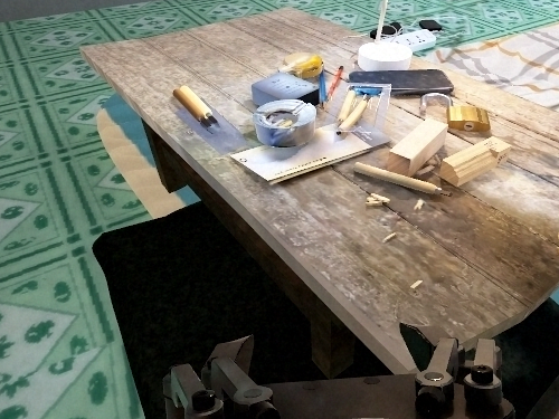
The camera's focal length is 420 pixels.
Give the depth of the blue-grey box at (284,81) relative to the camera.
Answer: 69.7 cm
Tell me if the round ashtray at (289,121) is beyond 45 cm from the camera.
Answer: Yes
What's the distance to the point at (129,284) from the camera position?
Answer: 77.5 cm
Between the pale carved wood block at (461,162) and the clear plastic packaging at (359,129), which is nearer the lens?
Answer: The pale carved wood block
Tell me how far it is between the printed card at (299,156) and the round ashtray at (289,121).
Answer: 7.2 cm
